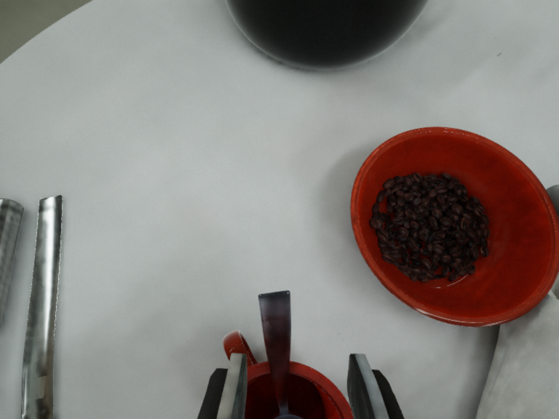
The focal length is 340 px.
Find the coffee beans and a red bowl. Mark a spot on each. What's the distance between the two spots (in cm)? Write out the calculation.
Coffee beans: pixel (456, 249), depth ≈ 29.8 cm
Red bowl: pixel (528, 215), depth ≈ 28.2 cm
Offset in the image plane ≈ 6.0 cm
Depth offset = 29.8 − 28.2 = 1.6 cm
Distance = √(offset in the image plane² + depth offset²) = √(6.0² + 1.6²) = 6.2 cm
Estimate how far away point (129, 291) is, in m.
0.291
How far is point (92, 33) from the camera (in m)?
0.392
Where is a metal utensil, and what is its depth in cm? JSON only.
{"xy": [271, 308], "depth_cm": 16.5}
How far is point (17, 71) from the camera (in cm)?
36.9
